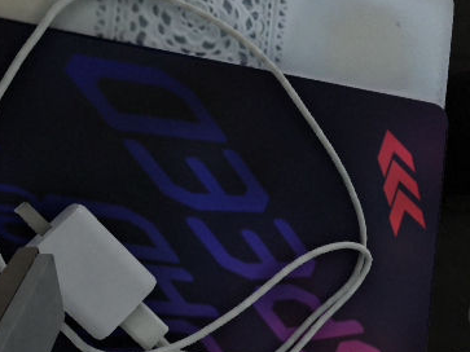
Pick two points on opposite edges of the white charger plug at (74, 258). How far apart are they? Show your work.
True size: about 7.0 cm
Opposite edges: (20, 204), (129, 313)
Apparent size = sqrt((129 - 20)^2 + (313 - 204)^2) = 154 px
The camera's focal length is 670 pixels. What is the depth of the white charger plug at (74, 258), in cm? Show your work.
Depth = focal length * true size / apparent size = 670 * 7.0 / 154 = 30.5 cm
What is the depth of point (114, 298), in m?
0.311
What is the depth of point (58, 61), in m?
0.325
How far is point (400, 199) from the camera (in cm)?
41.4
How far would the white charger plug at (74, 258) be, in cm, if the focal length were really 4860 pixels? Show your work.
Depth = focal length * true size / apparent size = 4860 * 7.0 / 154 = 220.9 cm
